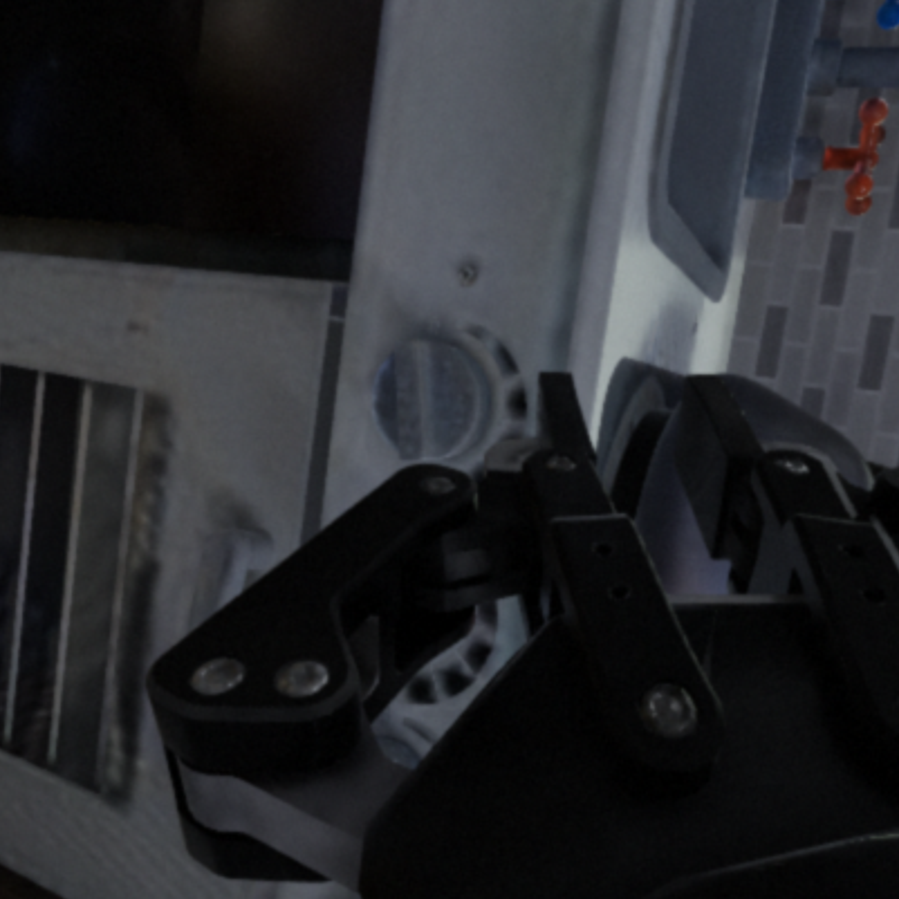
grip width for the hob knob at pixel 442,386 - 41 mm
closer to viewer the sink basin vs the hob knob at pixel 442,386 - the hob knob
